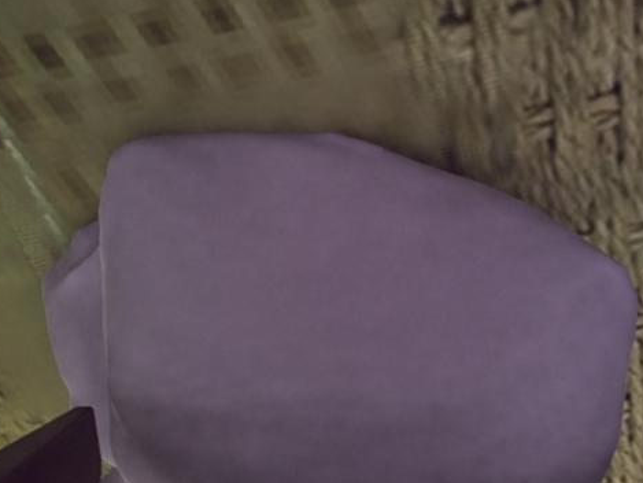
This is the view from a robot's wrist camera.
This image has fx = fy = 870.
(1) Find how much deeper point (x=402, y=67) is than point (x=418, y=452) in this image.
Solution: approximately 1.2 inches
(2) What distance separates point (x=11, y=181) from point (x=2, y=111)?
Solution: approximately 0.6 inches
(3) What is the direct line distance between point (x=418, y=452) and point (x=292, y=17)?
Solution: approximately 2.7 inches
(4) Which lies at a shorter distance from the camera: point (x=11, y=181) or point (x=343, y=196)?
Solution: point (x=343, y=196)
